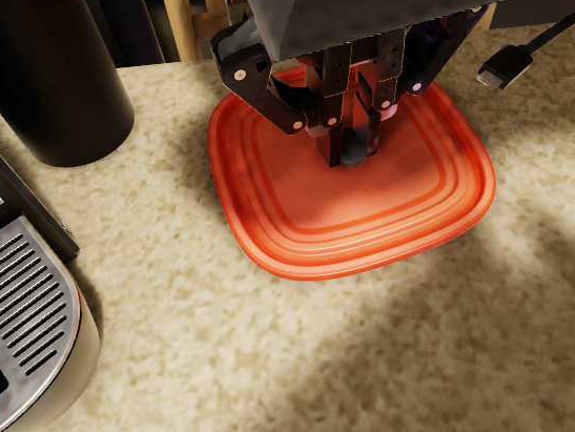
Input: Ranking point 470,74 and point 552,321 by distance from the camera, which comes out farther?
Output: Point 470,74.
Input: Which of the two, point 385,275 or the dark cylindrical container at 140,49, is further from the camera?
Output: The dark cylindrical container at 140,49.
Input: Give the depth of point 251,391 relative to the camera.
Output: Around 22.5 centimetres.
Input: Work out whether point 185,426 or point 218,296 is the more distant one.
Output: Point 218,296.
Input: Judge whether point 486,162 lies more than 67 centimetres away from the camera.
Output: No.
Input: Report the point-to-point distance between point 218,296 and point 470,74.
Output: Around 23.3 centimetres.
